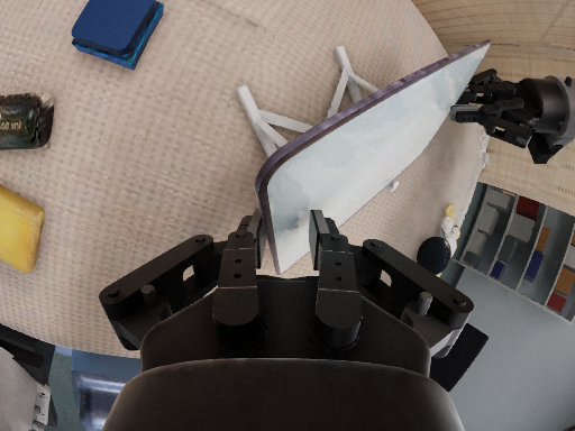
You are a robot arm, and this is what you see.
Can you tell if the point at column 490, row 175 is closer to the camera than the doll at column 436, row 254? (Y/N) N
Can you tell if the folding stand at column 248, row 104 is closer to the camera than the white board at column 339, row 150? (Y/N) N
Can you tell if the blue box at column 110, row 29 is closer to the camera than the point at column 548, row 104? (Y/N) Y
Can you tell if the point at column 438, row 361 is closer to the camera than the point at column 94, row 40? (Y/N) N
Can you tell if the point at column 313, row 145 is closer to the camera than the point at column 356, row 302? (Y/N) N
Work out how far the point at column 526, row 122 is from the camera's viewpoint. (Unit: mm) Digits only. 189
